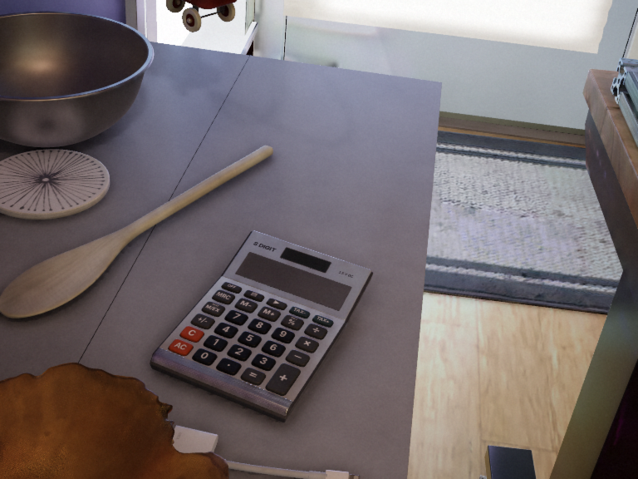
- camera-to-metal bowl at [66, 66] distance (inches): 34
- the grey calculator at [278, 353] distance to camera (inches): 22
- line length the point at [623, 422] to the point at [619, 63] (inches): 15
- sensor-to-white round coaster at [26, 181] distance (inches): 28
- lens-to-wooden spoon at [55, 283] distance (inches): 24
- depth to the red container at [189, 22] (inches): 30
